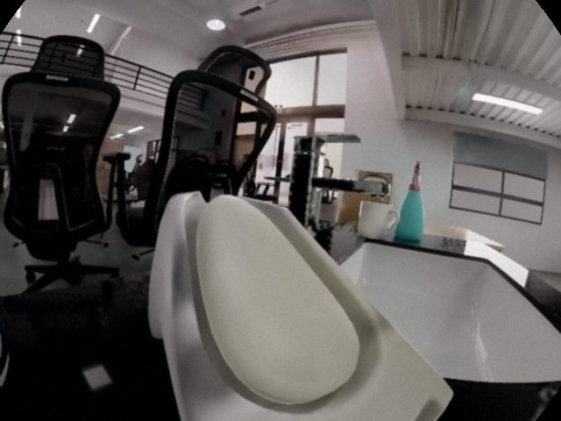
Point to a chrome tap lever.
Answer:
(300, 141)

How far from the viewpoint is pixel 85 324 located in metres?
0.09

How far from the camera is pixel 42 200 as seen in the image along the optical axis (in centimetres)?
50.5

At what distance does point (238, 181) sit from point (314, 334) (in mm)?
988

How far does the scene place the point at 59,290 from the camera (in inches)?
4.25

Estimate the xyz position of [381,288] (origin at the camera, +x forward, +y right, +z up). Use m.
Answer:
(0.455, 0.226, -0.173)

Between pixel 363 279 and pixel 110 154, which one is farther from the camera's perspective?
pixel 110 154

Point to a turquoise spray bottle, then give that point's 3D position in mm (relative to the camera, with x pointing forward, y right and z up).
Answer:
(408, 224), at (513, 322, -34)

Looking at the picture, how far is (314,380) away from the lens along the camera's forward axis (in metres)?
0.04

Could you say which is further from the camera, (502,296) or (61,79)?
(61,79)

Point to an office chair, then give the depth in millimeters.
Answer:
(63, 108), 475 millimeters

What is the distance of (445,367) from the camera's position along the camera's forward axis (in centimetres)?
23.9

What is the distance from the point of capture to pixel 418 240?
20.30 inches

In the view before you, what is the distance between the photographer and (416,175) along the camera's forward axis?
493mm

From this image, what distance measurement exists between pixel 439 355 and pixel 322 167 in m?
0.39

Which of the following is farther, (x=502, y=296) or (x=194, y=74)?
(x=194, y=74)

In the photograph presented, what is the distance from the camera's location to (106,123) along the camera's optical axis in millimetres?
628

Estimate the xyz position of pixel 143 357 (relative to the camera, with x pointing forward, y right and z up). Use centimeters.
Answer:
(8.4, -7.0, -7.5)

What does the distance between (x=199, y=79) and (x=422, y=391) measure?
0.76 m

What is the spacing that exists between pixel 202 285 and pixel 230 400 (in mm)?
42
